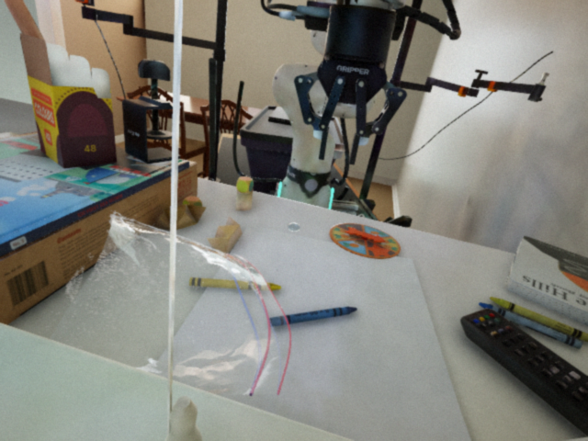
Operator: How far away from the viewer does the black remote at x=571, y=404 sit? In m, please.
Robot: 0.237 m.
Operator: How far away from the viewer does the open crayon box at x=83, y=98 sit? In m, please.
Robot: 0.352 m.
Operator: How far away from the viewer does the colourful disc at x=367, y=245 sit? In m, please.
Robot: 0.438 m.
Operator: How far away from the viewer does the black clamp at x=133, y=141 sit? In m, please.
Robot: 0.415 m.
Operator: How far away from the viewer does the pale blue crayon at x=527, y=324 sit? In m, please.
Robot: 0.335 m.
